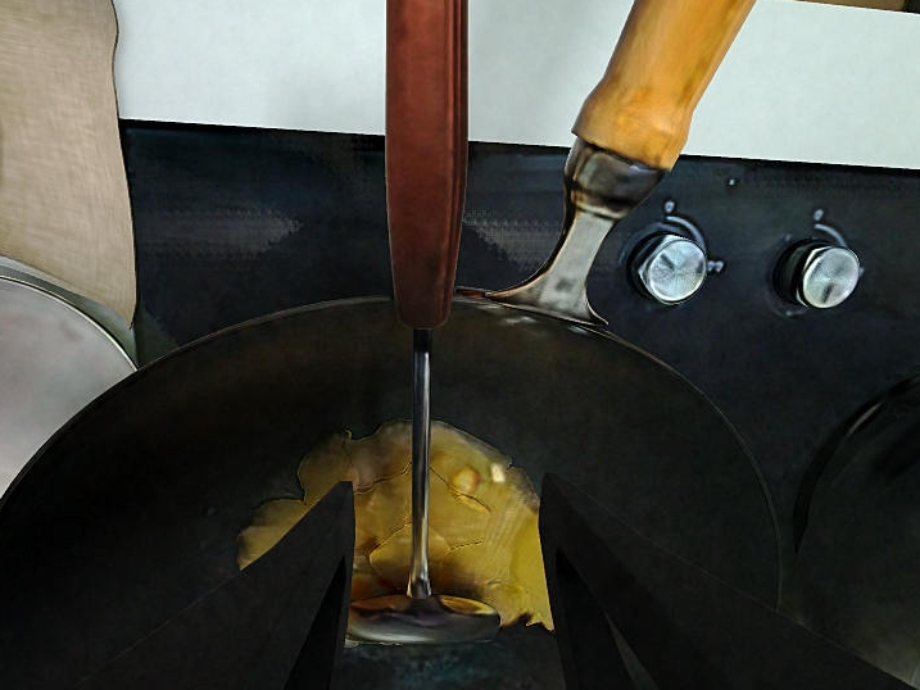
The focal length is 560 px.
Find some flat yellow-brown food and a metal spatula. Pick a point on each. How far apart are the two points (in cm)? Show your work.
Flat yellow-brown food: pixel (449, 450), depth ≈ 30.5 cm
Metal spatula: pixel (436, 94), depth ≈ 13.2 cm
Gap across the image ≈ 11.9 cm
Depth gap = 30.5 - 13.2 = 17.3 cm
Distance = √(gap across the image² + depth gap²) = √(11.9² + 17.3²) = 21.0 cm
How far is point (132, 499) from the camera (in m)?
0.257
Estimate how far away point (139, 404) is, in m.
0.212
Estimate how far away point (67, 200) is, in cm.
31.1
